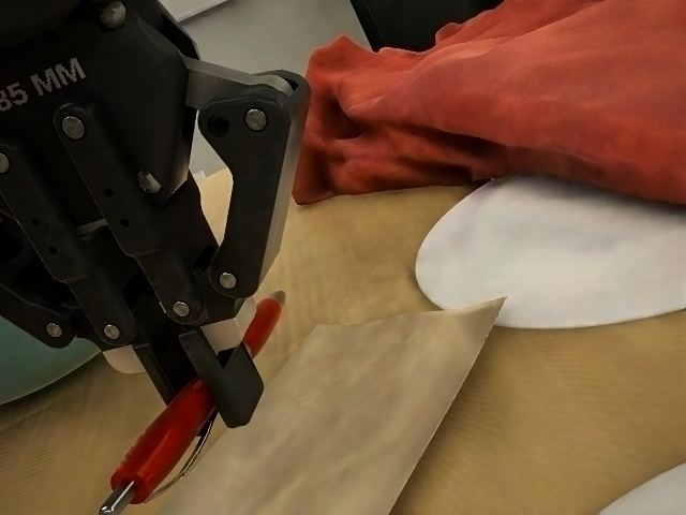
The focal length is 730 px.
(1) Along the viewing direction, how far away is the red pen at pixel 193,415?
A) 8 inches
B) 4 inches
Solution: A) 8 inches
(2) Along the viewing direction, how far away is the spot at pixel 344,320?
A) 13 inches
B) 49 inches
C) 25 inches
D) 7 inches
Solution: A) 13 inches
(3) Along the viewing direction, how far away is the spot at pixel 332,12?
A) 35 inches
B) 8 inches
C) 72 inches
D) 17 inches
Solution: C) 72 inches
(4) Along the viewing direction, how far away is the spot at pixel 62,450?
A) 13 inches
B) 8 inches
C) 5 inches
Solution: A) 13 inches
